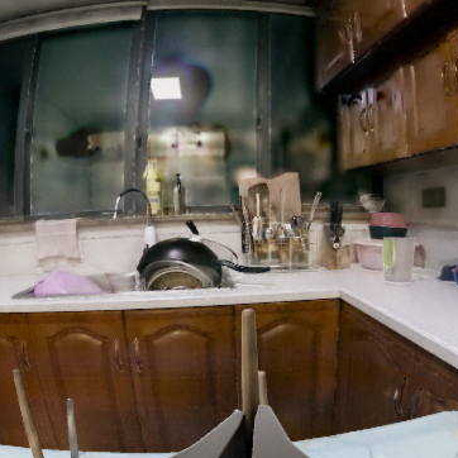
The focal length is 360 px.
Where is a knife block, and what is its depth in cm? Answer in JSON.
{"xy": [329, 249], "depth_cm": 159.2}
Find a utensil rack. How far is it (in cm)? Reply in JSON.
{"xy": [295, 251], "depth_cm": 156.3}
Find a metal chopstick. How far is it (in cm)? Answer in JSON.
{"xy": [74, 444], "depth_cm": 13.7}
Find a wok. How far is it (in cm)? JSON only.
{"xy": [182, 256], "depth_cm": 118.7}
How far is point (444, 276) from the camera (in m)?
1.291
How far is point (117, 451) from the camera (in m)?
1.125
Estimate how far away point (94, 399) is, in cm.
108.0
